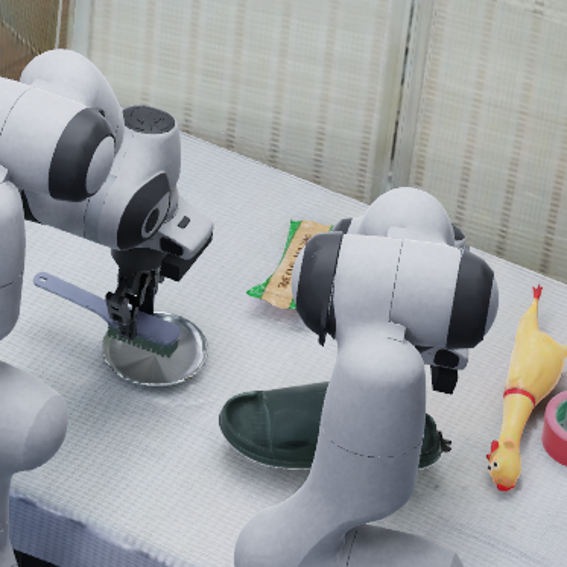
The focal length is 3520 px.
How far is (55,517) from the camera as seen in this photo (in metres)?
4.351

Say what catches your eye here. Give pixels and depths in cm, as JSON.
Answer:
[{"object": "yellow rubber chicken", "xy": [532, 344], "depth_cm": 450.7}, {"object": "blue-gray utensil", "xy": [55, 286], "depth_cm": 451.9}]

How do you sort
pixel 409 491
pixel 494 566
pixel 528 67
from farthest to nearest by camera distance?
pixel 528 67 → pixel 494 566 → pixel 409 491

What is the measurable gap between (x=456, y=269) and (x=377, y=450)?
0.681ft

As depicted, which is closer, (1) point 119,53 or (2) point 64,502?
(2) point 64,502

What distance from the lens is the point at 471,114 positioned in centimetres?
478.6

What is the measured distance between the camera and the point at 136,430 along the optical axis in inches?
175.25

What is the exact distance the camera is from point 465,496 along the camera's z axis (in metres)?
4.406

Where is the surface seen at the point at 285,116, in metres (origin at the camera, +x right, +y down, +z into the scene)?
(0.002, -0.232, 4.880)

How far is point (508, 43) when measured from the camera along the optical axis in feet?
15.382

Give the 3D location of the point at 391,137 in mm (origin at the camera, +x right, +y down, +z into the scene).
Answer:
(149, -201, 4849)

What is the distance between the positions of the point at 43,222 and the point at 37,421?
1.329 ft

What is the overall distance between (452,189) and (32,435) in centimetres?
112.1

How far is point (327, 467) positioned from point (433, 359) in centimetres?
53.5

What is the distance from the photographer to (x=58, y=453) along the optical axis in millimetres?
4411

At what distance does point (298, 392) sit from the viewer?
4.365 metres

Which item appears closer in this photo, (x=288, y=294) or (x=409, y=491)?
(x=409, y=491)

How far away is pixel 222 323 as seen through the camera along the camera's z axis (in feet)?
15.115
